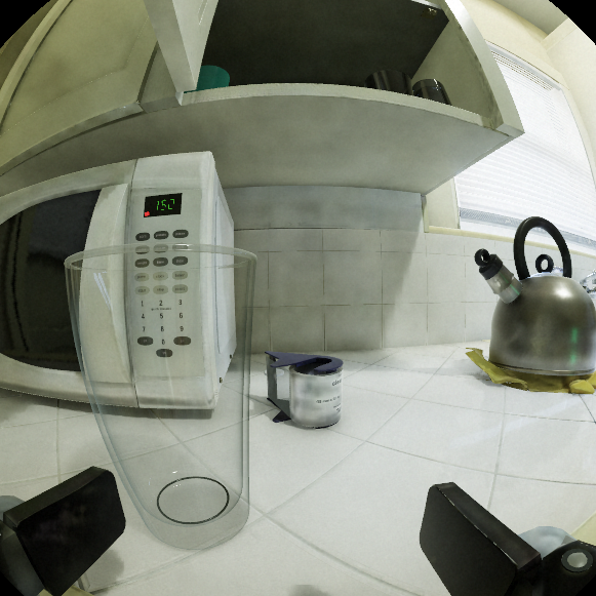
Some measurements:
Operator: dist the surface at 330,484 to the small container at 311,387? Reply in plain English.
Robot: 8.8 centimeters
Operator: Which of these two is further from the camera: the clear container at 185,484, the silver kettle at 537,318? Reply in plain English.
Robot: The silver kettle is deeper.
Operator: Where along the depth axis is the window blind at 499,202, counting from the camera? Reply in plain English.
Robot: It's 57.3 centimeters away.
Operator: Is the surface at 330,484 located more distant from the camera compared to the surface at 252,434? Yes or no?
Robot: no
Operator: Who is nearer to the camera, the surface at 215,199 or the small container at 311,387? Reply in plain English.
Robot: The small container at 311,387 is closest.
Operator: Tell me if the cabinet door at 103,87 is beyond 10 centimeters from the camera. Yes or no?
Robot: yes
